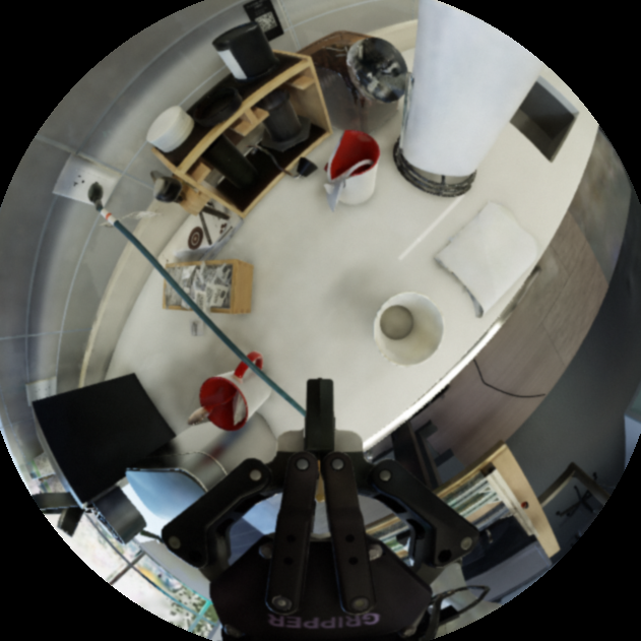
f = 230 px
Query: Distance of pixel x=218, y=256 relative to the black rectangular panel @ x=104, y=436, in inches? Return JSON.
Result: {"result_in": 18.9}
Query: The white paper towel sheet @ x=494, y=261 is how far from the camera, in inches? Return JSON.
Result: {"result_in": 12.7}
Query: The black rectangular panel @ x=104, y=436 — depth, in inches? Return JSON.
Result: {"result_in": 12.1}
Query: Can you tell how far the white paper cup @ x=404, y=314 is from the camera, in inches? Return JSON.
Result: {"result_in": 14.3}
